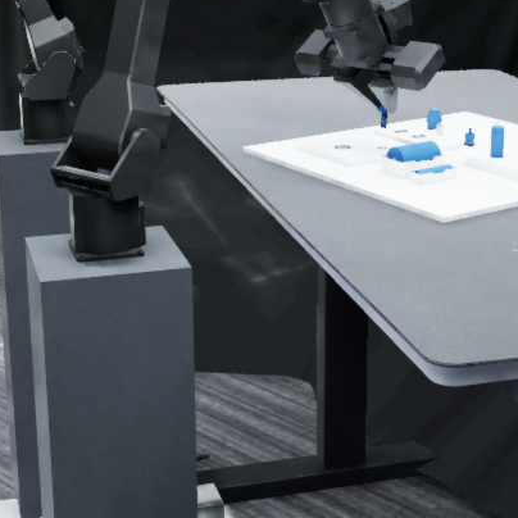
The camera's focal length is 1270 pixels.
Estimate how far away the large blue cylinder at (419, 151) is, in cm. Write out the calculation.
Real span ≈ 6.4 cm
Edges: (387, 157), (439, 148)
Span in the image = √((439 − 387)² + (157 − 148)²) = 53 px
Depth = focal length × real span ÷ span in the image = 1270 × 6.4 ÷ 53 = 153.4 cm
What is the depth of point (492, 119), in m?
1.785
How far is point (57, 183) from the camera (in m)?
1.219
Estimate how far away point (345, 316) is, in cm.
222.3
